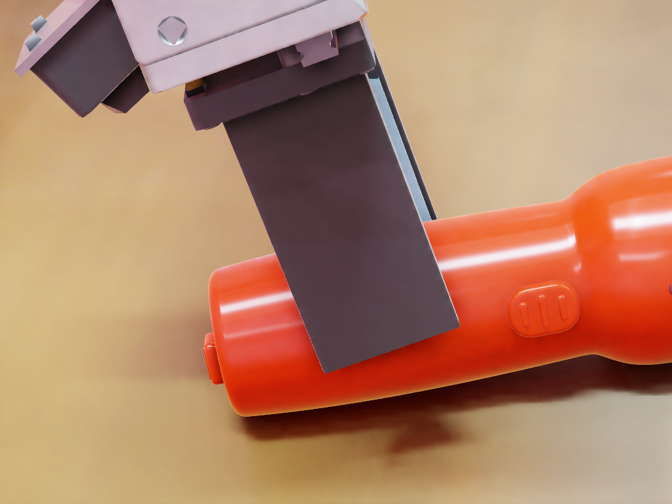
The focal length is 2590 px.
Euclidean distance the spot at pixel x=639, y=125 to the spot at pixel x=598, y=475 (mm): 151
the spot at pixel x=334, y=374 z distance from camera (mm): 565
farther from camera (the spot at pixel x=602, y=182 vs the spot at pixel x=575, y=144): spot at pixel x=575, y=144
